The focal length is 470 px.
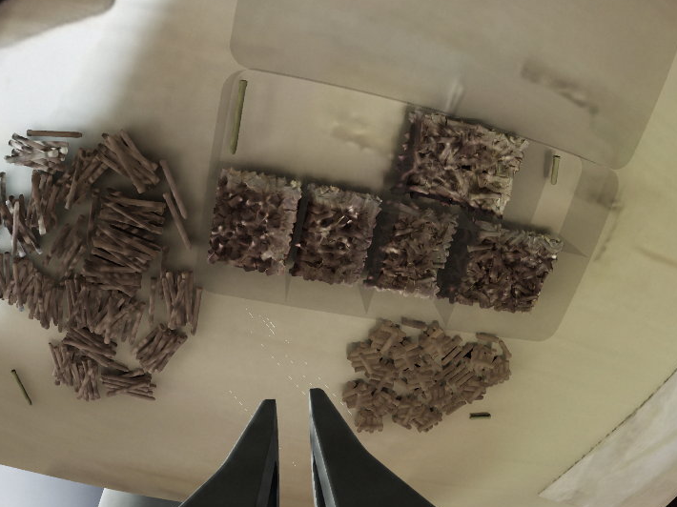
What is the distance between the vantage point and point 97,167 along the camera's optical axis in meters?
0.129

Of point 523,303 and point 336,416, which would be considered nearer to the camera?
point 336,416

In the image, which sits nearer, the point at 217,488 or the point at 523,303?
the point at 217,488

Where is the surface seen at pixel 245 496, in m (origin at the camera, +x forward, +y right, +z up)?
(0.064, -0.014, -0.037)

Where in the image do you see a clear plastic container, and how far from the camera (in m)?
(424, 23), 0.103 m

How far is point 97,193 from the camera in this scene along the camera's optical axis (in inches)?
5.22

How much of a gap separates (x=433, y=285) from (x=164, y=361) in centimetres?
9.9

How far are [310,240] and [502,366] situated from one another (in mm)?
95

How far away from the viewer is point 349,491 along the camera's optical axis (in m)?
0.061

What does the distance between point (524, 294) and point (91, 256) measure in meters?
0.151

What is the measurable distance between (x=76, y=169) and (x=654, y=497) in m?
0.406

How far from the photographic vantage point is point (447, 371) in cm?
17.6

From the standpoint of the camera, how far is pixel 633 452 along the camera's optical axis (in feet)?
0.744

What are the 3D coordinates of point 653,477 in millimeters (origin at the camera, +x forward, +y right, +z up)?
(246, 220, -152)

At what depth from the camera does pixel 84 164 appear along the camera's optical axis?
12.6cm

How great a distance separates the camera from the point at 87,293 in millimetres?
145

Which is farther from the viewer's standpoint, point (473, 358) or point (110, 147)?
point (473, 358)

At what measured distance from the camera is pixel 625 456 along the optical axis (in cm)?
22.6
